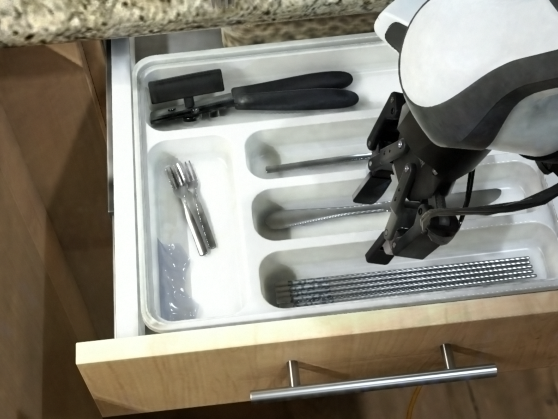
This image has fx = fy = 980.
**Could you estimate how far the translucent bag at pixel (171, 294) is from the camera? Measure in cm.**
86.1 centimeters

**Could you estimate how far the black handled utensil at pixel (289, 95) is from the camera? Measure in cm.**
95.7 centimeters

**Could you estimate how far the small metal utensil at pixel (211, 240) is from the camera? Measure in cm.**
89.2 centimeters

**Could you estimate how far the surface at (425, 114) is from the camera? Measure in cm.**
55.2 centimeters

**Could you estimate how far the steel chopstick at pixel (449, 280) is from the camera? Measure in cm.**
86.1 centimeters

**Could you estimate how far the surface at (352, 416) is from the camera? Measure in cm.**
158.0 centimeters

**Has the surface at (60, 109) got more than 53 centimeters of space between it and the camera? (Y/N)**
Y

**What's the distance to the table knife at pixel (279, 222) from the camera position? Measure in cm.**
89.8 centimeters

